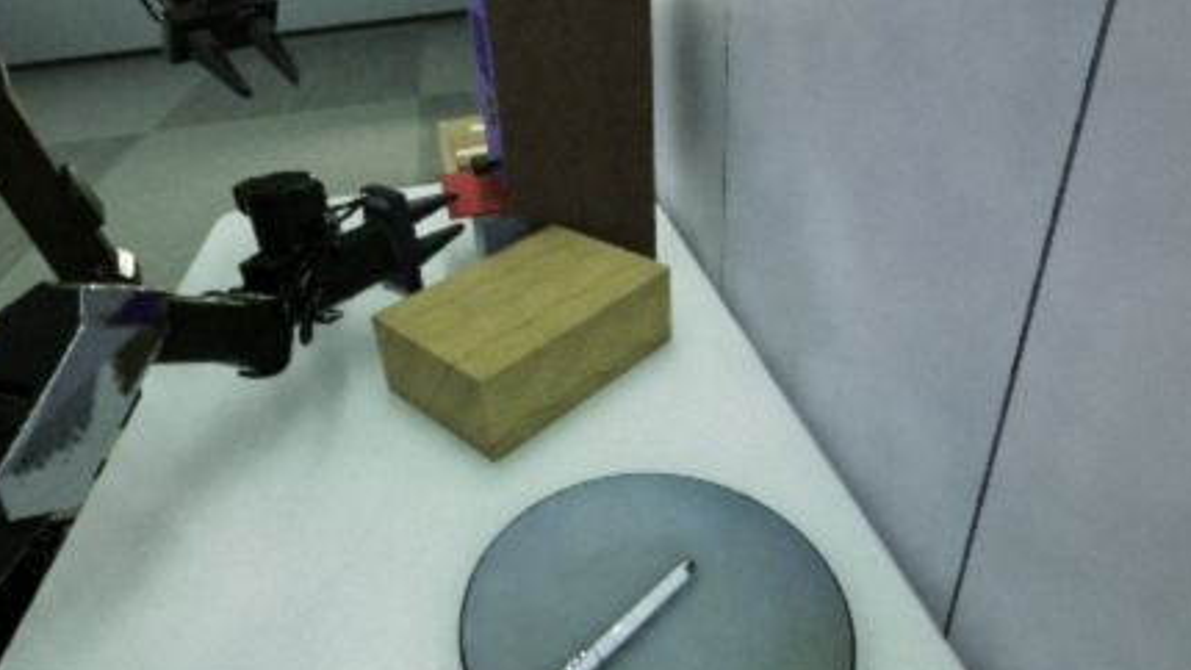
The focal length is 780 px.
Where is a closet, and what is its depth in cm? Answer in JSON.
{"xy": [577, 153], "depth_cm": 75.3}
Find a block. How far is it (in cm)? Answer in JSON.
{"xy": [466, 350], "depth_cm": 60.2}
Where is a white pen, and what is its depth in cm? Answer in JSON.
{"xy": [657, 593], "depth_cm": 47.1}
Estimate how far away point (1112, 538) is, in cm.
30.6
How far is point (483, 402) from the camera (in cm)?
57.6
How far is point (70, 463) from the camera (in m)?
0.444
